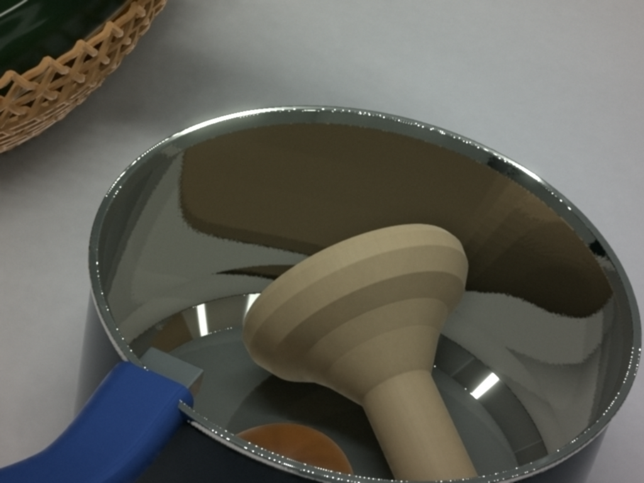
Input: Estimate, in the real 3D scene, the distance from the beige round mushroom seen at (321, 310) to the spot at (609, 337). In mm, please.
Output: 90 mm or so.
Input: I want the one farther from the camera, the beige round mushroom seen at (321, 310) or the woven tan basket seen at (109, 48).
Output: The woven tan basket is the more distant one.
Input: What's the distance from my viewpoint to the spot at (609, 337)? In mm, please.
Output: The depth is 630 mm.
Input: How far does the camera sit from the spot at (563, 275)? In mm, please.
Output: Somewhere near 658 mm.
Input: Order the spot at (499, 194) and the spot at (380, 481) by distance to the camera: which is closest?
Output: That's the spot at (380, 481).
